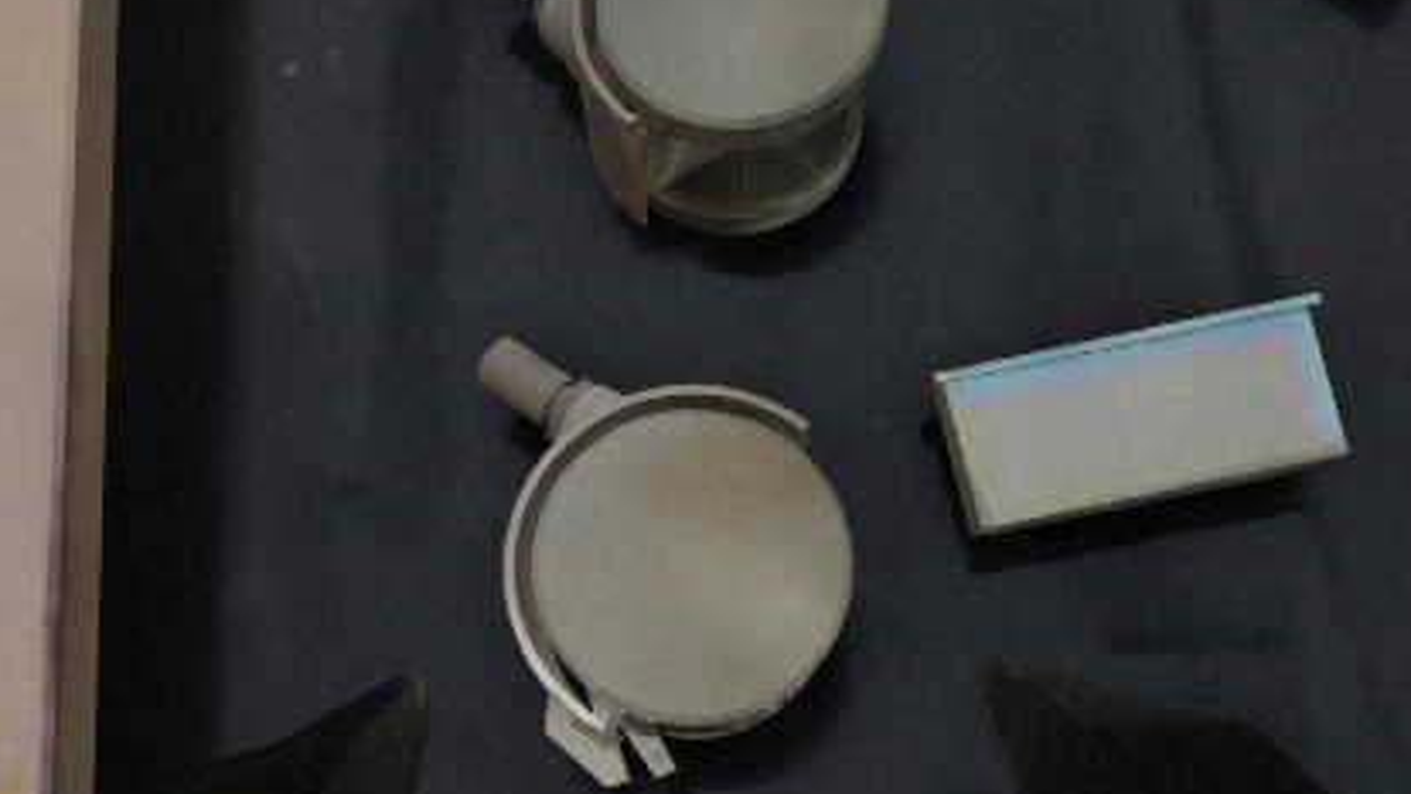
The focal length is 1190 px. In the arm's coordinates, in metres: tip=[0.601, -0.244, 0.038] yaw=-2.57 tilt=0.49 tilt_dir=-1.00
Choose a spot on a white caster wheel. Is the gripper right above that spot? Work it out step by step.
White caster wheel: pixel (669, 581)
Spot straight below the gripper: (696, 688)
Error right in the image ≈ -0.002 m
Error up in the image ≈ 0.015 m
Image right, in the arm's axes = (cos(yaw), sin(yaw)) = (cos(-2.57), sin(-2.57)) = (-0.841, -0.541)
Image up, in the arm's axes = (-sin(yaw), cos(yaw)) = (0.541, -0.841)
Move = error right · image right + error up · image up = -0.002 · (-0.841, -0.541) + 0.015 · (0.541, -0.841) = (0.010, -0.012) m
Goal = tip + move = (0.601, -0.244) + (0.010, -0.012) = (0.611, -0.256) m
Distance to move = √(0.010² + (-0.012)²) = 0.016 m
Lined up (within 0.02 m)? 0.016 < 0.02, so yes
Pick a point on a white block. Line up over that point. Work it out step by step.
White block: pixel (1218, 397)
Spot straight below the gripper: (696, 688)
Error right in the image ≈ 0.078 m
Error up in the image ≈ 0.040 m
Image right, in the arm's axes = (cos(yaw), sin(yaw)) = (cos(-2.57), sin(-2.57)) = (-0.841, -0.541)
Image up, in the arm's axes = (-sin(yaw), cos(yaw)) = (0.541, -0.841)
Move = error right · image right + error up · image up = 0.078 · (-0.841, -0.541) + 0.040 · (0.541, -0.841) = (-0.044, -0.076) m
Goal = tip + move = (0.601, -0.244) + (-0.044, -0.076) = (0.557, -0.320) m
Distance to move = √((-0.044)² + (-0.076)²) = 0.088 m
Lined up before the move (within 0.02 m)? 0.088 ≥ 0.02, so no
